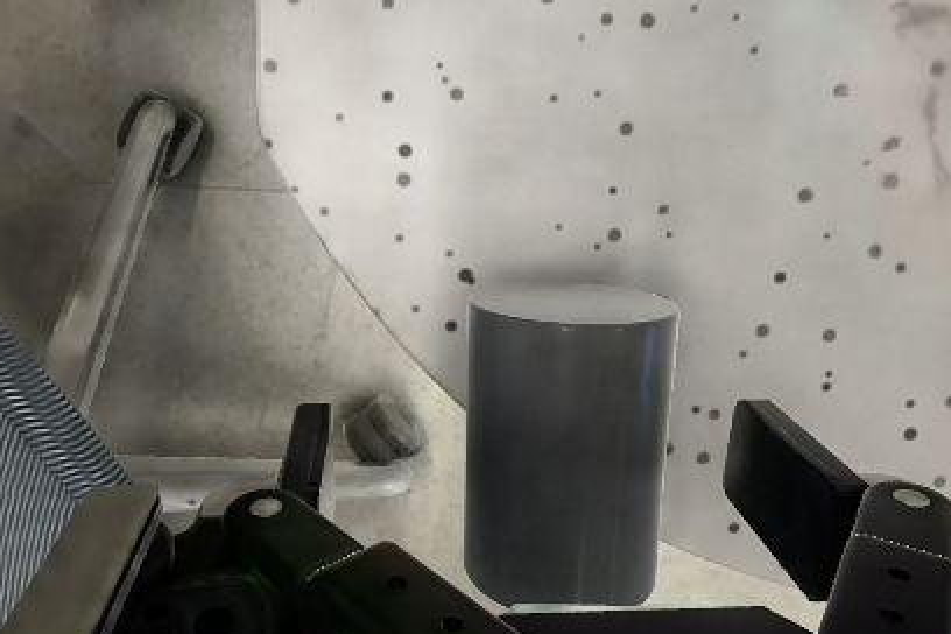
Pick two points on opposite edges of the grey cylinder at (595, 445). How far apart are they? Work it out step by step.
Physical size ~ 4.0 cm
Edge pixels: (466, 444), (666, 446)
Apparent size = sqrt((666 - 466)**2 + (446 - 444)**2) = 200 px
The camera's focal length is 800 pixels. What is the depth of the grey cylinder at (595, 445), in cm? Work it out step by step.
Depth = focal length * physical size / apparent size = 800 * 4.0 / 200 = 16.0 cm
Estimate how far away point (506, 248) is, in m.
0.185
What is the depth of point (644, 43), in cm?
17.4
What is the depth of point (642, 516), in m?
0.159
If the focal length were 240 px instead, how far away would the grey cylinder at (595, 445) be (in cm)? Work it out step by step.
Depth = focal length * physical size / apparent size = 240 * 4.0 / 200 = 4.8 cm
